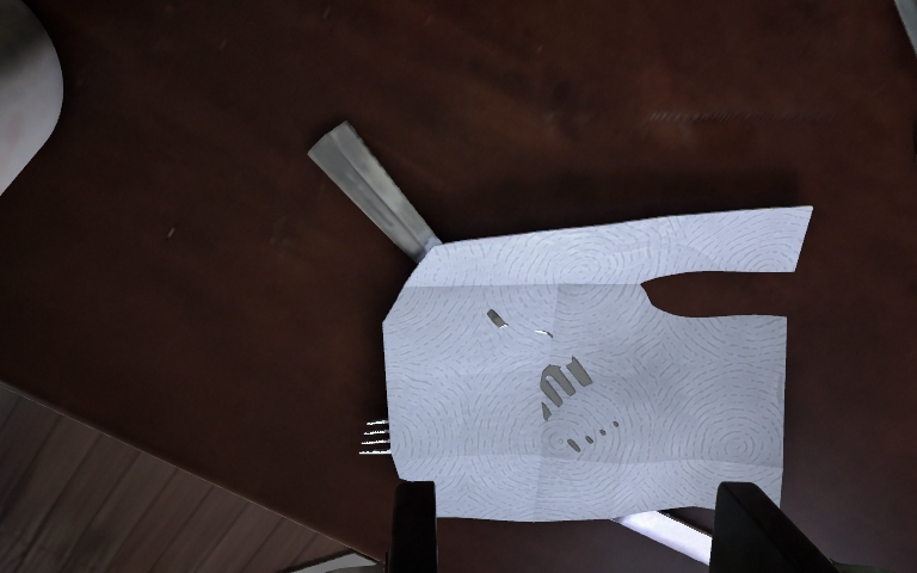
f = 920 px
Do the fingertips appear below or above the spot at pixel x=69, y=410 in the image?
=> below
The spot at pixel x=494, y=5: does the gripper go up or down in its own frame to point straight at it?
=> up
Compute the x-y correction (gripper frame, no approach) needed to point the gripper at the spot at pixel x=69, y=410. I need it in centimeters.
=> left: 16.5 cm; down: 4.7 cm
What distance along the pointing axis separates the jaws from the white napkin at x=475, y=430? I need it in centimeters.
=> 20.1 cm
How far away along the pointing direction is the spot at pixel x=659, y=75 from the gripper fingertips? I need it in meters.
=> 0.172 m
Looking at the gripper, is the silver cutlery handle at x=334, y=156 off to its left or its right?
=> left
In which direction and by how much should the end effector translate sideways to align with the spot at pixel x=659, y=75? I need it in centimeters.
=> right: 6.0 cm
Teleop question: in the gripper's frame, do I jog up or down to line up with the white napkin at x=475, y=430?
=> down
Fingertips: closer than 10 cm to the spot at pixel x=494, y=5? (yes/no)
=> no
